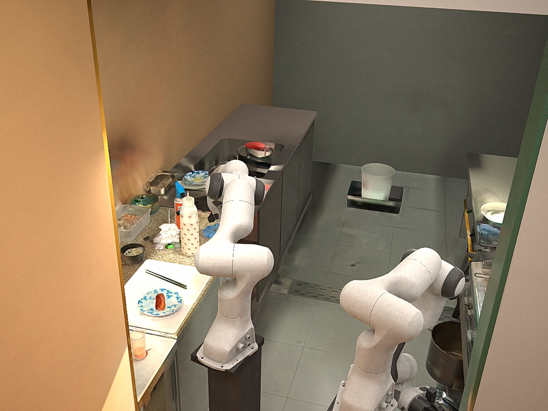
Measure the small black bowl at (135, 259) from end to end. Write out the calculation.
Real span ≈ 10.2 cm
Endpoints: (121, 253), (144, 253)
Span in pixels = 144 - 121 = 23 px
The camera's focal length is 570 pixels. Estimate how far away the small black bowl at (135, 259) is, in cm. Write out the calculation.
Distance from the camera = focal length × real span / span in pixels = 570 × 10.2 / 23 = 252.8 cm
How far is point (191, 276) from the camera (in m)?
2.305
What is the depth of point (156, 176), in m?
3.082
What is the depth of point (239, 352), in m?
1.919
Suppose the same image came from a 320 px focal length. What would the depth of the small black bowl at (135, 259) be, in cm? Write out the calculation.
Distance from the camera = focal length × real span / span in pixels = 320 × 10.2 / 23 = 141.9 cm
